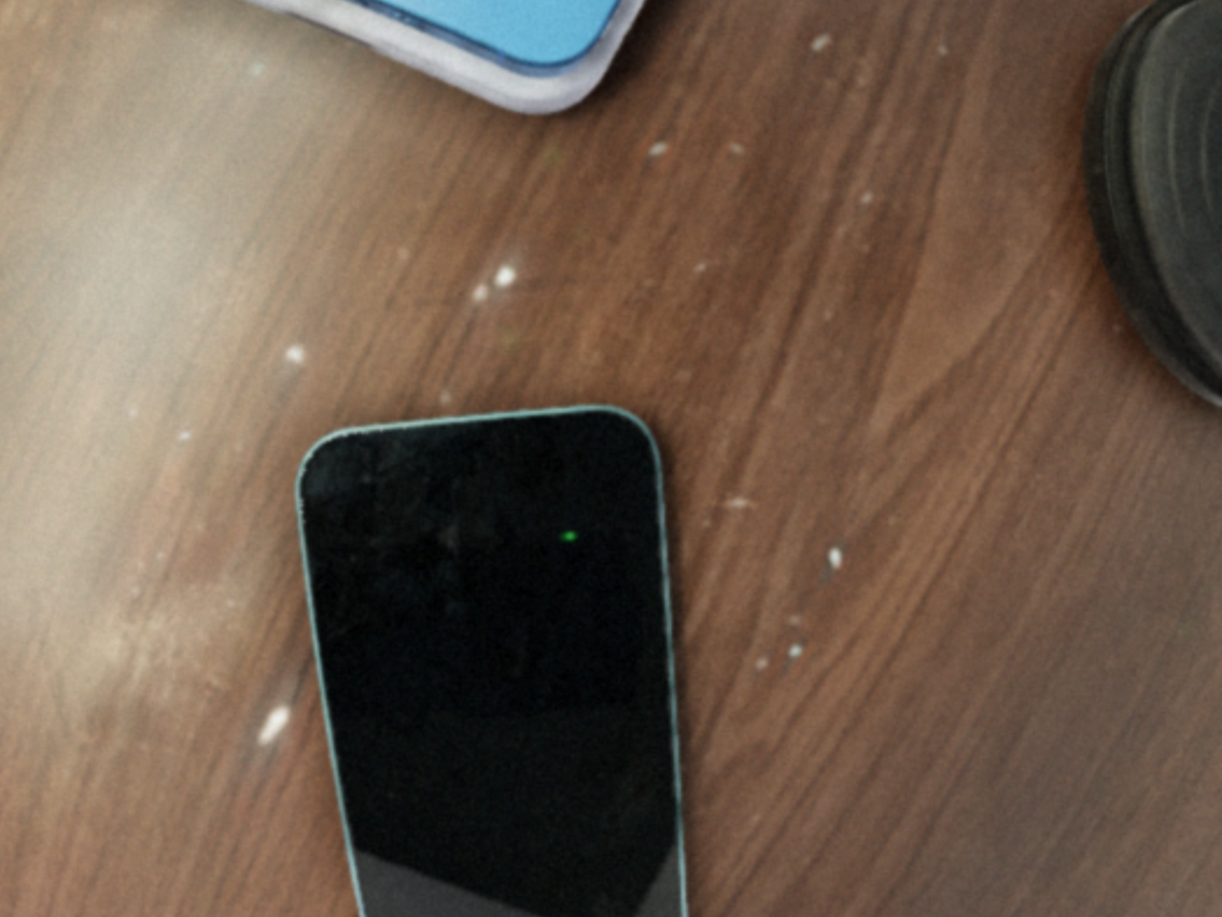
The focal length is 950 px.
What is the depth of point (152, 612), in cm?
18.5
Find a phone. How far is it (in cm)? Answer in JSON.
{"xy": [530, 675], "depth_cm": 18.6}
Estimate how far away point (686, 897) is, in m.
0.208
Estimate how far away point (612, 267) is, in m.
0.184
